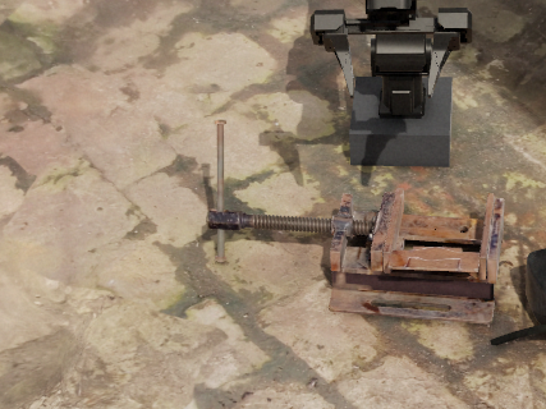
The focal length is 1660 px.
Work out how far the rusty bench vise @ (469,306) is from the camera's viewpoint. 7.0 ft
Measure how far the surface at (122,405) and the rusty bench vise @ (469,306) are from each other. 1.5 ft
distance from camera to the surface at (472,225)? 7.2 ft
